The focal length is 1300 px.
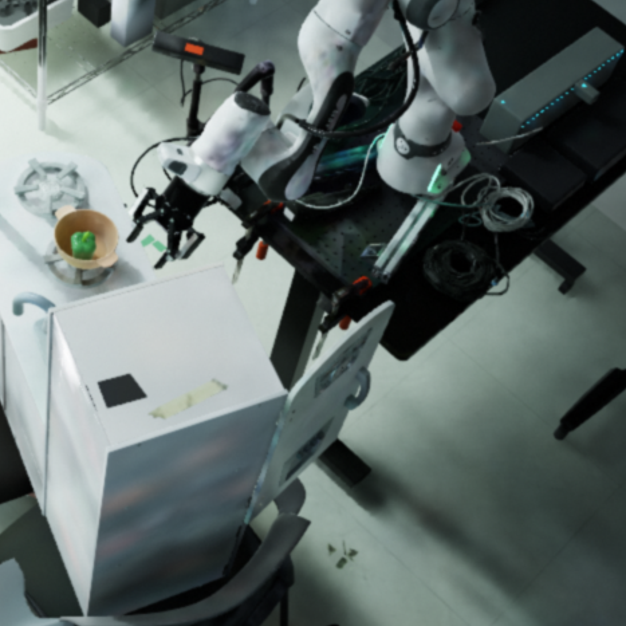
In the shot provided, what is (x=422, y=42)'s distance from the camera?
2436mm

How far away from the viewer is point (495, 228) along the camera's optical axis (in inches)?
112.60

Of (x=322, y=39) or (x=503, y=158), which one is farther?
(x=503, y=158)

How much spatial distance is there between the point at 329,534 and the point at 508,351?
0.783 m

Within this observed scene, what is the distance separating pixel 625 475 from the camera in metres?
3.475

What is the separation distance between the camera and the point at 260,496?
7.435 ft

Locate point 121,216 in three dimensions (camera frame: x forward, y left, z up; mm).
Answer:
(2546, 376, 189)

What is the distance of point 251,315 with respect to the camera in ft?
11.666

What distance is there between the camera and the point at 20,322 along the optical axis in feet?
7.807

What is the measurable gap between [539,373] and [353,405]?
1443 millimetres

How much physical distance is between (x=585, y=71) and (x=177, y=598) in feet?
4.989

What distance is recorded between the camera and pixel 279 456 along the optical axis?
2162mm

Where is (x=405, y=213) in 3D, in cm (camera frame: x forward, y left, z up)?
(285.9, -20.3, 21.8)

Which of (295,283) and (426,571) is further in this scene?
(426,571)

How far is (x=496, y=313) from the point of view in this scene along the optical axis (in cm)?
370.5

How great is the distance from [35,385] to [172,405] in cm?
49.4

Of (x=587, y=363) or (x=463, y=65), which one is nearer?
(x=463, y=65)
